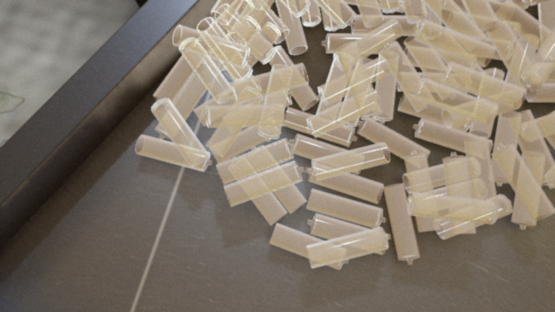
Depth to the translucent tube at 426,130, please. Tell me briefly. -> About 28.1 centimeters.
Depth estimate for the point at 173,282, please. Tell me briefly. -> Looks like 27.3 centimeters.
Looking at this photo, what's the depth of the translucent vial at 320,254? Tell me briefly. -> The camera is 24.8 centimeters from the translucent vial at 320,254.
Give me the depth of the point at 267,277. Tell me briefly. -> Approximately 27.4 centimeters.
